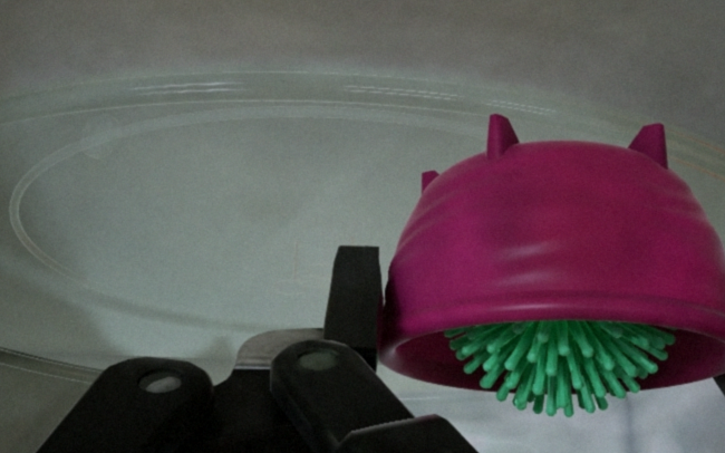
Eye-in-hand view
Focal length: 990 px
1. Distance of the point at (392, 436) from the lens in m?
0.100 meters
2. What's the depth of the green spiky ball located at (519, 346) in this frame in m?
0.152 meters
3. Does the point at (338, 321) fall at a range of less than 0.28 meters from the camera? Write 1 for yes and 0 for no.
1
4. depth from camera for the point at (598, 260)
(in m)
0.136 meters
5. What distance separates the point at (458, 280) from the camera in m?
0.141 meters
